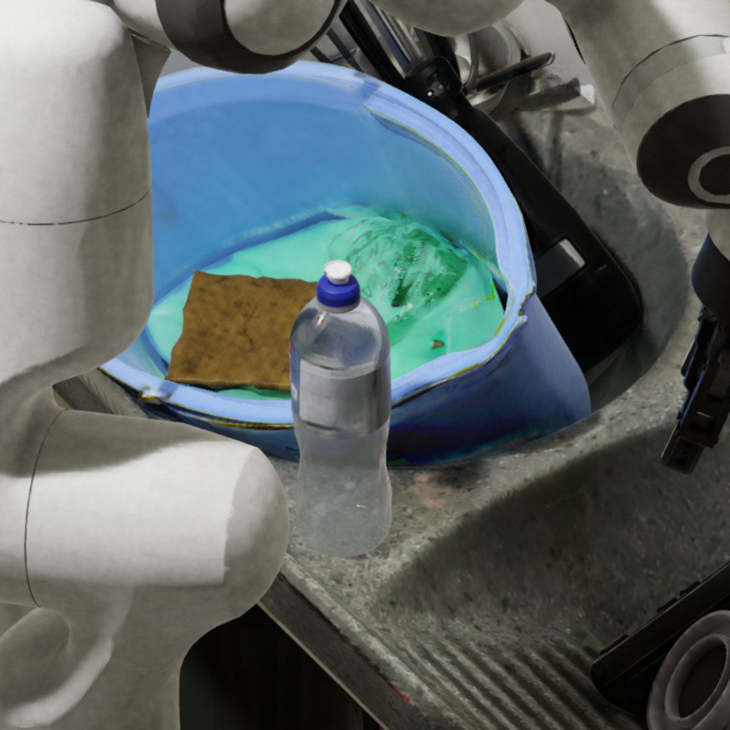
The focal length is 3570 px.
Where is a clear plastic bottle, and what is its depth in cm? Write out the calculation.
Position in the image: (329, 474)
Endpoints: (293, 426), (389, 425)
Apparent size = √((389 − 293)² + (426 − 425)²) = 96 px
Real size ≈ 6.4 cm
Depth = focal length × real size / apparent size = 3570 × 6.4 / 96 = 238.0 cm
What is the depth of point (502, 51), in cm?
289.5
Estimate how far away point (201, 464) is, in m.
1.90
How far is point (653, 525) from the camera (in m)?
2.57
